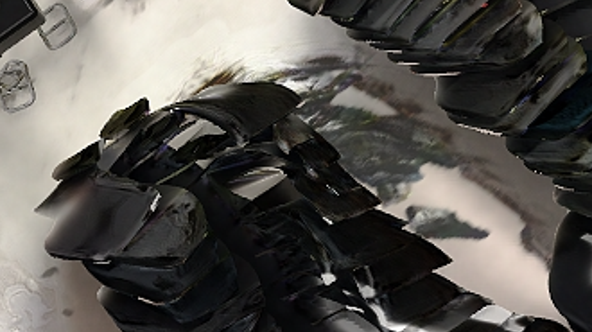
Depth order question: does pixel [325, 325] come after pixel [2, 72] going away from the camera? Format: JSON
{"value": false}
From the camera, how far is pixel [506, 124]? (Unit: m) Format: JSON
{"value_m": 1.67}
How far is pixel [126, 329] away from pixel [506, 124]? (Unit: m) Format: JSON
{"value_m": 0.25}
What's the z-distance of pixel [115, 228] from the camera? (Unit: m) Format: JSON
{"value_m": 1.77}
